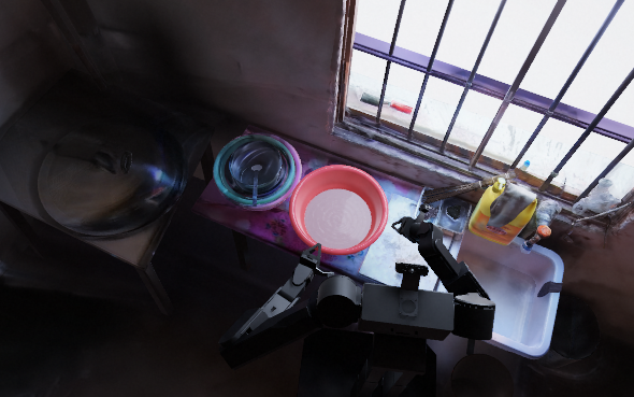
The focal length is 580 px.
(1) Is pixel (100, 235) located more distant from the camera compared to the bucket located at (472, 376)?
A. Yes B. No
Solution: B
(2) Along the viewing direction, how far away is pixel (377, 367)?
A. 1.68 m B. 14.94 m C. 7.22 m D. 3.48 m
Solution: A
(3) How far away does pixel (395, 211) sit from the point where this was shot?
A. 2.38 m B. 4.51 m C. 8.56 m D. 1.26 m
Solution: A
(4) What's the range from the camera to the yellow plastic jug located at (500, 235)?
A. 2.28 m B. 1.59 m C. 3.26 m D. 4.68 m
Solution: A
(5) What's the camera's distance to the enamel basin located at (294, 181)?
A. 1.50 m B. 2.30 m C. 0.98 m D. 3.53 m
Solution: B
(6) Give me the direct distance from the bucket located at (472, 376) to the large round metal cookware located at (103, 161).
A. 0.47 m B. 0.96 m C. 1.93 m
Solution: C
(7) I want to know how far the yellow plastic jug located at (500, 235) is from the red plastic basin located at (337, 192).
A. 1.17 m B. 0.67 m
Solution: B
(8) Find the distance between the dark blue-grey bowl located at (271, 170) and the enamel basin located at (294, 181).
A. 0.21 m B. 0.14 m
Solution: B
